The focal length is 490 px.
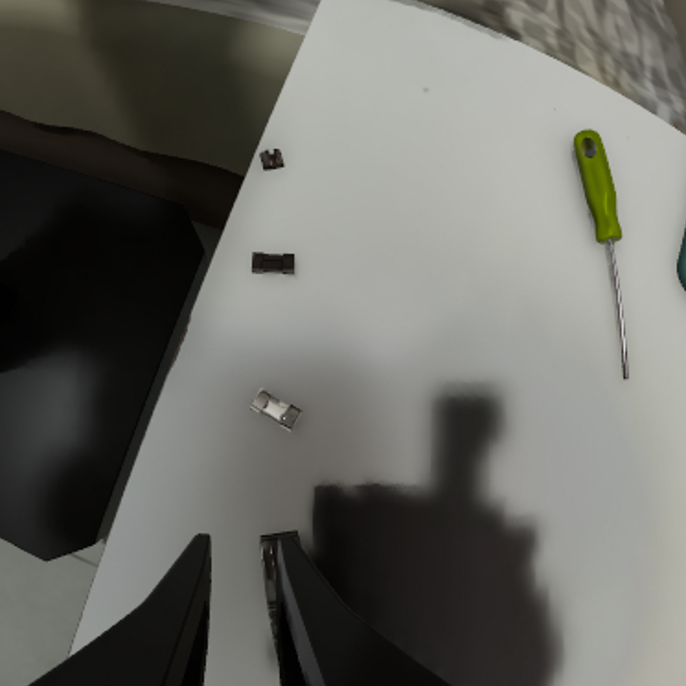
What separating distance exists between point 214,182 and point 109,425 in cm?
38.9

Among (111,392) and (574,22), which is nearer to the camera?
(574,22)

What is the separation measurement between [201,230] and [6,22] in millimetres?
620

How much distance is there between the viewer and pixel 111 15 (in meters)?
0.36

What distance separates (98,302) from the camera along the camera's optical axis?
0.67m

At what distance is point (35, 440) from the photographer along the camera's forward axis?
0.62 meters

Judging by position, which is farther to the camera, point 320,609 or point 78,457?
point 78,457

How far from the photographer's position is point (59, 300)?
2.160ft

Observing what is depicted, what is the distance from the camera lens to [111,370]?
0.66m

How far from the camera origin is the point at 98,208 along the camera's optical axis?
69.3 cm

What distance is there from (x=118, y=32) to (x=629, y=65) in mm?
583

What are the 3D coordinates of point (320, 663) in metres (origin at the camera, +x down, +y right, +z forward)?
(0.041, -0.001, 0.054)

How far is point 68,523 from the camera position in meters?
0.61

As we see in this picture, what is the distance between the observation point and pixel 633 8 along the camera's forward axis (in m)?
0.50

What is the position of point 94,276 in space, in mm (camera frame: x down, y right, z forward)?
(-97, -377, 676)

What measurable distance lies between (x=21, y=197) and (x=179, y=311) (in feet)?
1.15

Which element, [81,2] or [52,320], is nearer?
[81,2]

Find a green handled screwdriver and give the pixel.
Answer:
(604,192)
